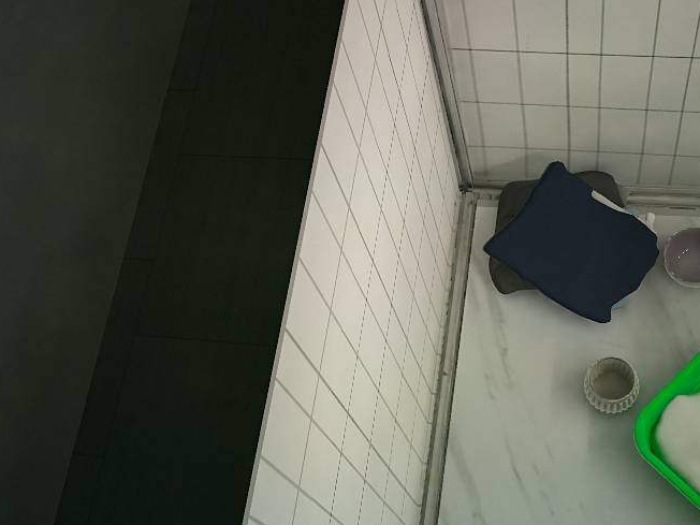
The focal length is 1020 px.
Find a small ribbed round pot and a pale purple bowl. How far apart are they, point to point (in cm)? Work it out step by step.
Small ribbed round pot: pixel (621, 388), depth ≈ 185.7 cm
Pale purple bowl: pixel (687, 246), depth ≈ 193.3 cm
Gap across the image ≈ 29.7 cm
Depth gap = 193.3 - 185.7 = 7.6 cm
Distance = sqrt(gap across the image^2 + depth gap^2) = sqrt(29.7^2 + 7.6^2) = 30.7 cm
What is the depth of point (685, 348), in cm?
186.7
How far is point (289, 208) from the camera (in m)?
3.044
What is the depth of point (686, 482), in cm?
173.0
